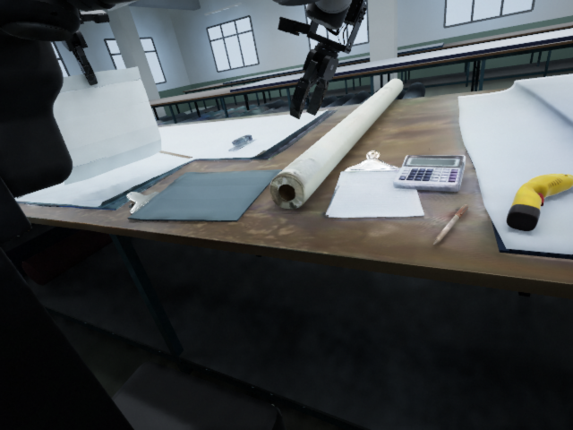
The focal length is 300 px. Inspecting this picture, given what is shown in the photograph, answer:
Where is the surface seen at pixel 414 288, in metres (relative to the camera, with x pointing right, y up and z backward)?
(0.576, -0.331, -1.342)

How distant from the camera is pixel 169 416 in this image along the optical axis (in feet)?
2.93

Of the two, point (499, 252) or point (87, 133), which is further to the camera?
point (87, 133)

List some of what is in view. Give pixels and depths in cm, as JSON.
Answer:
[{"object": "white calculator", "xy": [422, 167], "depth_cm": 76.5}, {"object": "long white roll", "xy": [327, 151], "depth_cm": 83.5}, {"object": "silver clip", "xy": [375, 163], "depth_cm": 85.0}]

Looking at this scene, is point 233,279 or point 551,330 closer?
point 551,330

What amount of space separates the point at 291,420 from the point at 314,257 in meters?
0.82

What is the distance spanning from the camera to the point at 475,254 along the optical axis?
47.7 centimetres

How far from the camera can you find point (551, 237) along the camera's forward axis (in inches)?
18.55

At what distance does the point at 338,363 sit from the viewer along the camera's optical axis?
108.8 centimetres

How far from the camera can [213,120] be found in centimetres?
236.3

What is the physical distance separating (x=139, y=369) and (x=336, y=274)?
0.93m

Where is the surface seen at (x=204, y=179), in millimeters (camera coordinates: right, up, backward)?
(-287, 124, -1047)

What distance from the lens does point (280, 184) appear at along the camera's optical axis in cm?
70.5

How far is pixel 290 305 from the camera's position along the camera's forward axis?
138.1 cm

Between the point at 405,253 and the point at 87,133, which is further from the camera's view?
the point at 87,133

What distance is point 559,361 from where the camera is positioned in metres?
0.96

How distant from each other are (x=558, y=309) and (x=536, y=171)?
0.79 meters

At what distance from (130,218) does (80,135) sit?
0.47m
